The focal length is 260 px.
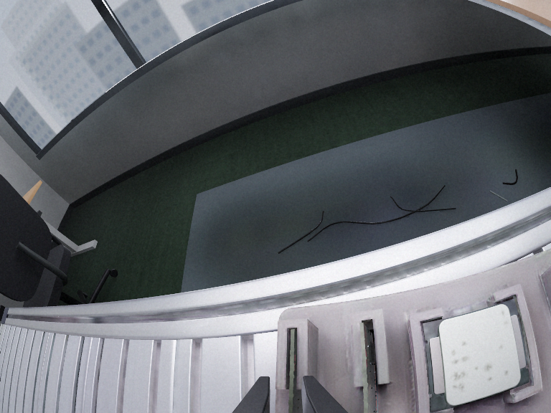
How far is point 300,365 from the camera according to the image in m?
0.105

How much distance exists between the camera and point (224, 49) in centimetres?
155.2

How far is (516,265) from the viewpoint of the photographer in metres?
0.106

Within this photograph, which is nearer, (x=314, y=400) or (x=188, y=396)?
(x=314, y=400)

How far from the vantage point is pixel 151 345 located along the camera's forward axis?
174 mm

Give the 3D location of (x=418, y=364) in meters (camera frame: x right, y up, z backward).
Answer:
(0.065, -0.072, -0.093)

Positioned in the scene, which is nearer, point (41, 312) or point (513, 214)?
point (513, 214)

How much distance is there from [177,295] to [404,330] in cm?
16.7

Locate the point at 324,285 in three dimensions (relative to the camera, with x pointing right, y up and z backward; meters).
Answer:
(0.031, -0.050, -0.159)

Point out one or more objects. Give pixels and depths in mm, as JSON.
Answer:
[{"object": "silver cpu", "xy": [463, 344], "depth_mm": 87}, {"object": "ram stick", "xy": [293, 408], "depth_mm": 91}, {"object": "memory stick", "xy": [368, 402], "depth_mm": 82}]

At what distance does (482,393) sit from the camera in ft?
0.227

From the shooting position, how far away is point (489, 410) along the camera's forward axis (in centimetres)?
7.0

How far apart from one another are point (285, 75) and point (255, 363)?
190.2 cm

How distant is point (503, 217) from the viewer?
0.432 ft

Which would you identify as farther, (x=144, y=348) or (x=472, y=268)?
(x=144, y=348)

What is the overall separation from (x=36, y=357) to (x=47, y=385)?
2.55 inches

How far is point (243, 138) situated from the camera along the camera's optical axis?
1.916m

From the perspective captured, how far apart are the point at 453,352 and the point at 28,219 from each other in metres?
1.496
